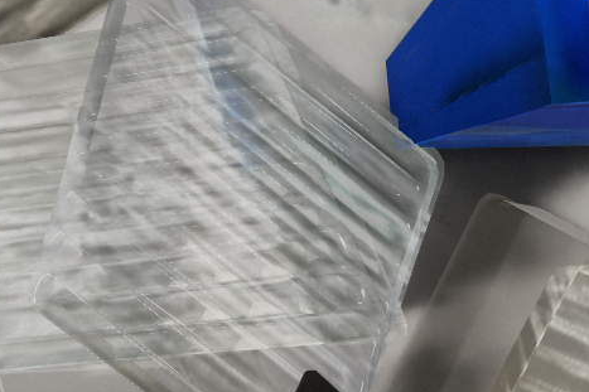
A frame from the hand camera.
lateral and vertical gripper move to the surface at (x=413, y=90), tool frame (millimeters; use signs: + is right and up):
[42, 108]
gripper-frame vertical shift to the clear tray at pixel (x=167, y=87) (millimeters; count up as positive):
111
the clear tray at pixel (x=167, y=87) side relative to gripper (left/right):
left
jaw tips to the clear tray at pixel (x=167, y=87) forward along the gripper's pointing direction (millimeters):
11
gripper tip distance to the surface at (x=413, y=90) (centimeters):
11.6
